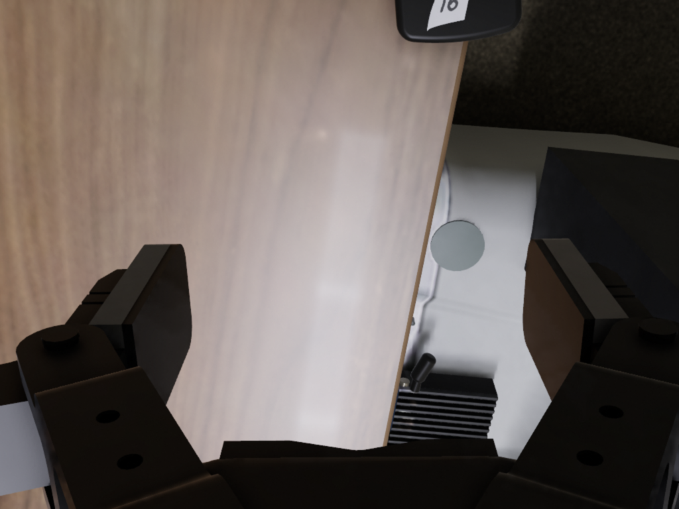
Quick one: depth of the surface at x=359, y=160? I need it in cm. Answer in a sentence.
Answer: Measured from the camera, the surface at x=359, y=160 is 32.2 centimetres away.
left or right of the gripper, the surface at x=308, y=8? Answer in a sentence.
Answer: For alignment with the surface at x=308, y=8, the direction of travel is left.
what is distance of the surface at x=308, y=8 to the camera
I need it in cm. Answer in a sentence.
Answer: The range from the camera to the surface at x=308, y=8 is 30.0 centimetres.
What's the distance from my viewpoint to the surface at x=34, y=246? I need it in cm. Answer in a sentence.
Answer: The camera depth at the surface at x=34, y=246 is 33.9 centimetres.
Sideways, where's the surface at x=34, y=246 compared to the fingertips? I need it in cm. Answer in a sentence.
Answer: The off-center distance of the surface at x=34, y=246 from the gripper centerline is 13.7 centimetres left.
